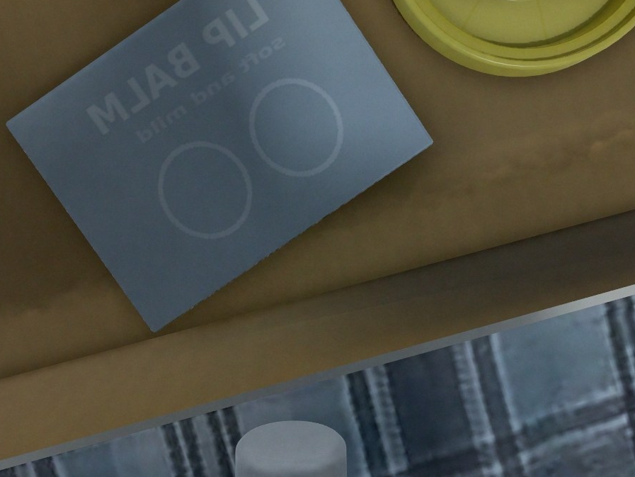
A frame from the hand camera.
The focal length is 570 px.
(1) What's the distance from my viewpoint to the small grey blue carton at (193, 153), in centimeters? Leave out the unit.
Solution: 10.5
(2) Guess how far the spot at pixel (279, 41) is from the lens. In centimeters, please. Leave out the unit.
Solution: 10.4
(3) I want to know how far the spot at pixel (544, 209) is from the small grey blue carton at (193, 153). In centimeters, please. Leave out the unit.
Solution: 7.6
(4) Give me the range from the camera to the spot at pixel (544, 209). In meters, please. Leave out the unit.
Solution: 0.125
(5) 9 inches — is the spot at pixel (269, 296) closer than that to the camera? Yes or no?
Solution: yes
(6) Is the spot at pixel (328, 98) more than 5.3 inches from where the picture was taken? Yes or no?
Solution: no
